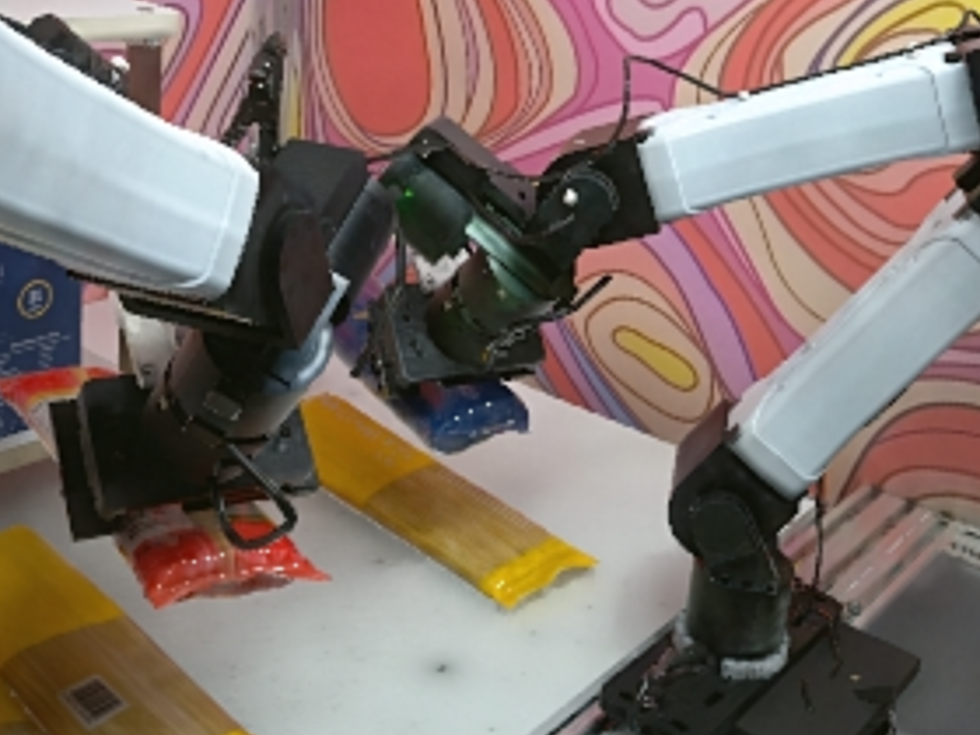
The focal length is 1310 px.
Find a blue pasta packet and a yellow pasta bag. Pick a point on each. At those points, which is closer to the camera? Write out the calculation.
Blue pasta packet: at (442, 418), depth: about 82.9 cm
Yellow pasta bag: at (145, 705), depth: about 69.1 cm
Depths: 69.1 < 82.9
Closer to the camera: yellow pasta bag
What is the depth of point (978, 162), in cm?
74.5
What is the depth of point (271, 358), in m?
0.54
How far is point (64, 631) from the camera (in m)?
0.74
